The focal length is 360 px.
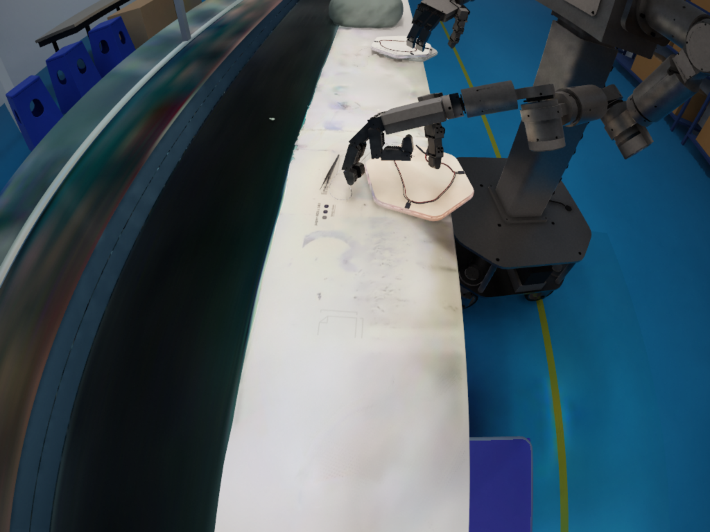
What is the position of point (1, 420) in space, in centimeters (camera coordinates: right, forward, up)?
(-67.6, 40.1, -29.6)

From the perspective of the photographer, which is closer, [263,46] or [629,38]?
[629,38]

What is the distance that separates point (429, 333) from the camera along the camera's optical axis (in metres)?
0.542

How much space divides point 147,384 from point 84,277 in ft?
0.966

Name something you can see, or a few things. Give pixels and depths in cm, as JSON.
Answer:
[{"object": "dark conveyor belt", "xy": [145, 392], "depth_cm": 47.4}, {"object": "white board", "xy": [392, 44], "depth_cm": 115.0}]

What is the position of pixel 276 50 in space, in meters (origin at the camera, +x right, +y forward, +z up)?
(-0.298, 1.184, 0.825)

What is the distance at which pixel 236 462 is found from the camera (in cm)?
42.4

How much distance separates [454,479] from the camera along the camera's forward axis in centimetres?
41.5

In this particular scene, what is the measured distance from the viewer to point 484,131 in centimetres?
210.2

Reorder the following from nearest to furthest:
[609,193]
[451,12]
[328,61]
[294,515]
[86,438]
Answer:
1. [294,515]
2. [86,438]
3. [451,12]
4. [328,61]
5. [609,193]

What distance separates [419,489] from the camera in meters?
0.409

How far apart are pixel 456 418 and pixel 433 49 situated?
1259 mm

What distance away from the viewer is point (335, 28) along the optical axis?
1.332 meters

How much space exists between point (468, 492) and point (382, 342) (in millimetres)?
257

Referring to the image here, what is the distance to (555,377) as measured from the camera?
1.200 m

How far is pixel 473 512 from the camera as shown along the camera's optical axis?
1.742ft

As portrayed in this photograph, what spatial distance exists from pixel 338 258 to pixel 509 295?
0.782 meters

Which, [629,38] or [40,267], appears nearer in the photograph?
[629,38]
